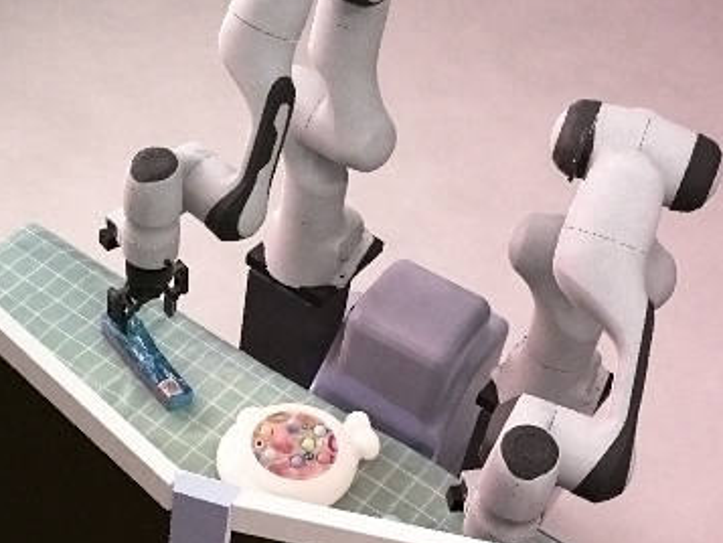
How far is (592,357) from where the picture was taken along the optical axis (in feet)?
7.479

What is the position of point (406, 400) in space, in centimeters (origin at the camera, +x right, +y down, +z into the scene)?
(8.0, 23.1, 242.9)

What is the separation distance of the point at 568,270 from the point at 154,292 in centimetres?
74.2

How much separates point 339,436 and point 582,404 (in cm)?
41.0

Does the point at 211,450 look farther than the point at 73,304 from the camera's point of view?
No

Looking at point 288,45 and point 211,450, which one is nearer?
point 288,45

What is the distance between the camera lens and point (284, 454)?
211.4 cm

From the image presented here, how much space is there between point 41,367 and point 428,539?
0.289 meters

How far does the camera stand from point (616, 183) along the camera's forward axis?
166.2 centimetres

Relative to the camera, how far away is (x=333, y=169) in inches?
90.74

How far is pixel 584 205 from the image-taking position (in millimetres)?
1677

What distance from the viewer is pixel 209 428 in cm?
219.0

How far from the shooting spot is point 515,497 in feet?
5.220

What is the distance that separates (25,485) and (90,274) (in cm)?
137.3

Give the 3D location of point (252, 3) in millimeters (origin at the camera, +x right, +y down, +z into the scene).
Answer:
(-154, -377, 1919)

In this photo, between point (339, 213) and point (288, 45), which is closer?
point (288, 45)

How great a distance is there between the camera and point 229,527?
0.879 meters
